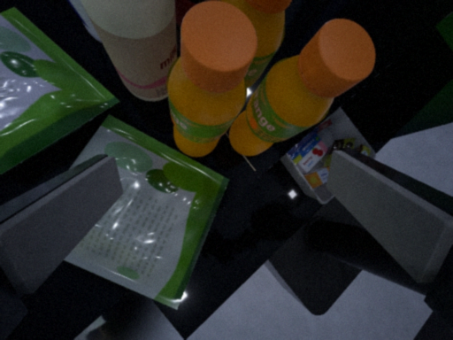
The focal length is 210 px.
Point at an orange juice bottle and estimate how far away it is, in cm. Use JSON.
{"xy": [295, 113], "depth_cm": 12.7}
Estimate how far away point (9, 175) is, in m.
0.196
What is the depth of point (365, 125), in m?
0.793
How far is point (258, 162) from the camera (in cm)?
25.0
